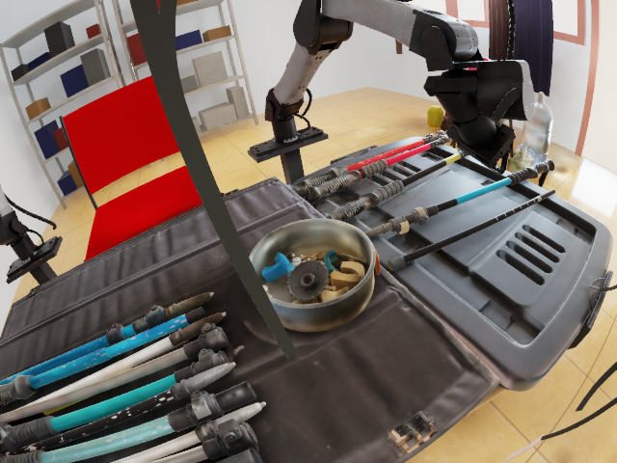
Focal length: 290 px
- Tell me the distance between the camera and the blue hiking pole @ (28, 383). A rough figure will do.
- 24 cm.
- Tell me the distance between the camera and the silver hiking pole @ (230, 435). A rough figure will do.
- 20 cm.
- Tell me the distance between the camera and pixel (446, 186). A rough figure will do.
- 64 cm.
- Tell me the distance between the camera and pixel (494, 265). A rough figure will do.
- 43 cm.
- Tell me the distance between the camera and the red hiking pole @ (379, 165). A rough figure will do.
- 68 cm.
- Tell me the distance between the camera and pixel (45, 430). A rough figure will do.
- 19 cm.
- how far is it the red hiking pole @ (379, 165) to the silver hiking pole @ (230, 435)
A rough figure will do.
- 64 cm.
